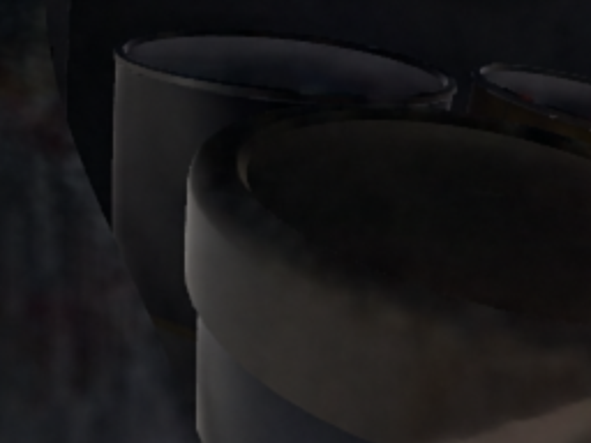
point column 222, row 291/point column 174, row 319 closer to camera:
point column 222, row 291
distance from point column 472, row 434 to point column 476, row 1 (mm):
352
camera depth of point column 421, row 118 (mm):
188
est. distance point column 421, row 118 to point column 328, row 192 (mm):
71
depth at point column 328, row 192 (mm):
127
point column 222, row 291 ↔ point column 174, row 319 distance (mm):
131
